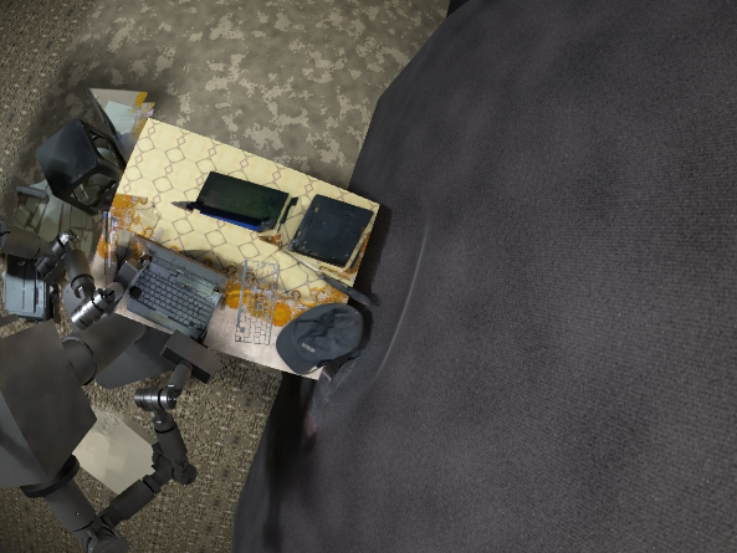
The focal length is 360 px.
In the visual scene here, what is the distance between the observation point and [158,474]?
0.728 m

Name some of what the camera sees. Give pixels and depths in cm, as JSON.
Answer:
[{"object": "dark grey cap", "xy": [326, 329], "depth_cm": 111.0}]

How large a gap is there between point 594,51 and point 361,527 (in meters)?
1.195

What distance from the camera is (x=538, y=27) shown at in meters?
0.701

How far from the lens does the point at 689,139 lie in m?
0.351

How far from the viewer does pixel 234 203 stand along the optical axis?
3.224 ft

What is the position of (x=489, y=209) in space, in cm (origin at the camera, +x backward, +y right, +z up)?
(-74.0, 26.6, 14.2)

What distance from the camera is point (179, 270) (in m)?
0.943

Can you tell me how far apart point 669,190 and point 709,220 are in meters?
0.082

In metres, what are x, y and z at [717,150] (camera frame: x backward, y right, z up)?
(-0.306, 0.500, 0.156)

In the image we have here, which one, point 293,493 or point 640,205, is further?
point 293,493

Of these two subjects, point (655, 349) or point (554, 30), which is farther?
point (554, 30)

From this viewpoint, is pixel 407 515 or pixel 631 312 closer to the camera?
pixel 631 312

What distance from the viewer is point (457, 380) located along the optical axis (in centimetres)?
66.4

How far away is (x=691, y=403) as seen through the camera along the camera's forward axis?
11.21 inches

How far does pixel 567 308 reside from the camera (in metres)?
0.501

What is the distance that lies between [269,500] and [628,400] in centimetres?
146.4

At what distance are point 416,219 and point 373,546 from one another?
96.1 centimetres
